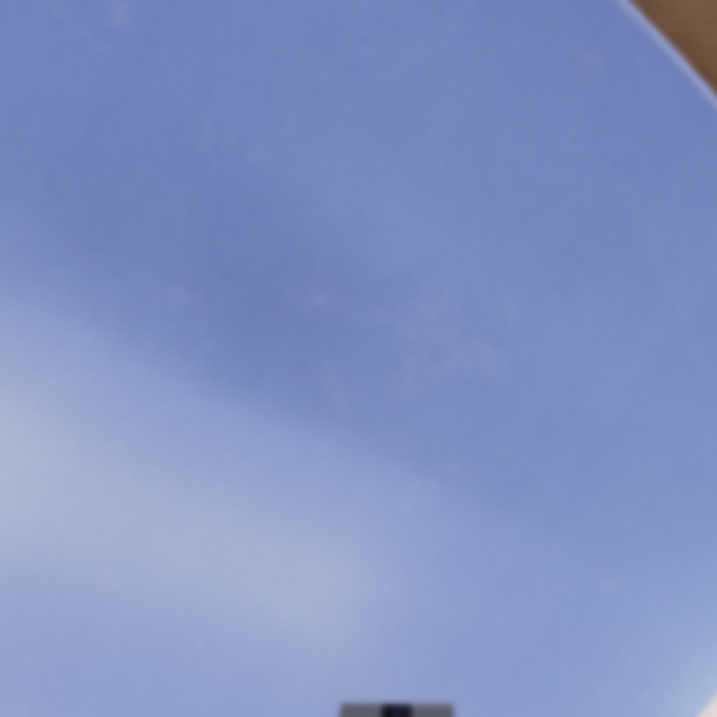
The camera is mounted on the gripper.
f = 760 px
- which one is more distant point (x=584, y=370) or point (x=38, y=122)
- point (x=584, y=370)
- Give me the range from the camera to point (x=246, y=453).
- about 13 centimetres
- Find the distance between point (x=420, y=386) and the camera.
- about 13 centimetres
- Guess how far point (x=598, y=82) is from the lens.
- about 12 centimetres
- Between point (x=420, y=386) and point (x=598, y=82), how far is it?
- about 6 centimetres
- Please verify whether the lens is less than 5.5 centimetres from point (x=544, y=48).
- no
